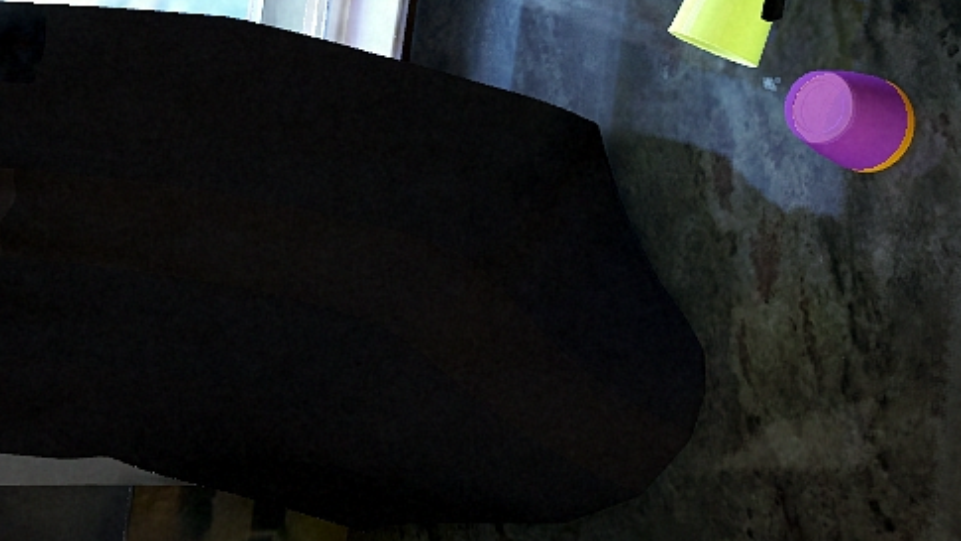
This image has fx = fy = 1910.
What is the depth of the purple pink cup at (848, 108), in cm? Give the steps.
Physical size ≈ 6.9 cm
Opposite edges: (825, 156), (866, 75)
Apparent size = √((866 - 825)² + (156 - 75)²) = 91 px
Distance from the camera = focal length · physical size / apparent size = 1910 · 6.9 / 91 = 144.8 cm
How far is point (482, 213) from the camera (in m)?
1.56
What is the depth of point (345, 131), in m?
1.45
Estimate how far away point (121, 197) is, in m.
1.36
